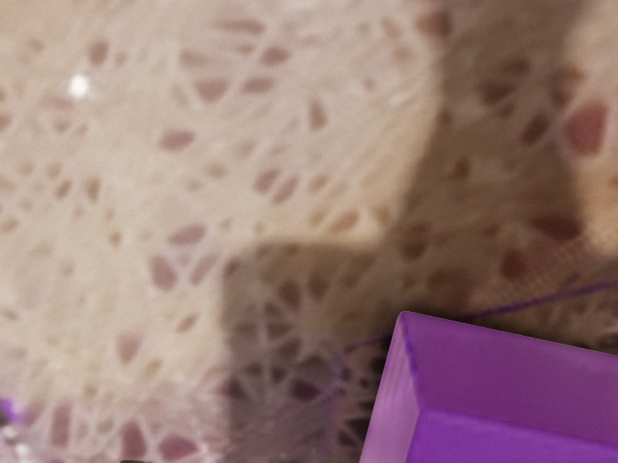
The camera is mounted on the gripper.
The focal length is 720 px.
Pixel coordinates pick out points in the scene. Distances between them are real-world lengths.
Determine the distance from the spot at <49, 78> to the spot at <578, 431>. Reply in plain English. It's about 0.124 m.
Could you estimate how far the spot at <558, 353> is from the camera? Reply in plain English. That's 0.156 m.
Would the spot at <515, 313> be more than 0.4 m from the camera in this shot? nope
